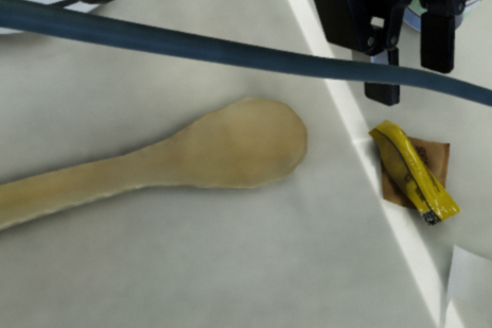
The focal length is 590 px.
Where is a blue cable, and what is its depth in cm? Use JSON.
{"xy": [66, 20], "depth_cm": 16.8}
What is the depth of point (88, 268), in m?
0.33
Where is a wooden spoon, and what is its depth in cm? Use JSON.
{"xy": [194, 154], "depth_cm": 38.2}
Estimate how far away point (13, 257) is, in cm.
32.6
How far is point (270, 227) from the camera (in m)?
0.37
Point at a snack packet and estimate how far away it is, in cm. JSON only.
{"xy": [421, 192], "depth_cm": 39.1}
